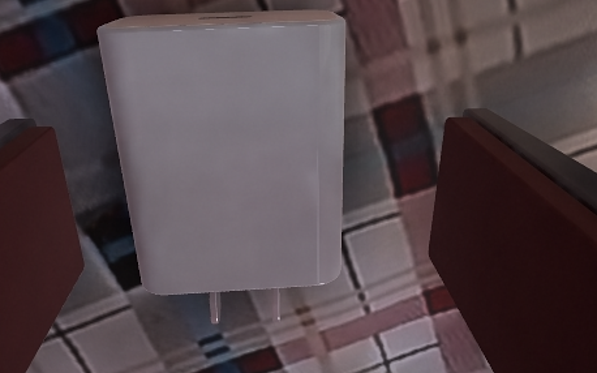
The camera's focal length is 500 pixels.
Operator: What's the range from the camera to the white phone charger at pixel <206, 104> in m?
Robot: roughly 0.076 m
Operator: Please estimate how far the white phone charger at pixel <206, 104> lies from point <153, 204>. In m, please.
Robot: roughly 0.019 m
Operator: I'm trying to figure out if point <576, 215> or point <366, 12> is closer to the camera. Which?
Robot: point <576, 215>
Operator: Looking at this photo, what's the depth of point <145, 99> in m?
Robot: roughly 0.074 m
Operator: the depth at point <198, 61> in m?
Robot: roughly 0.073 m
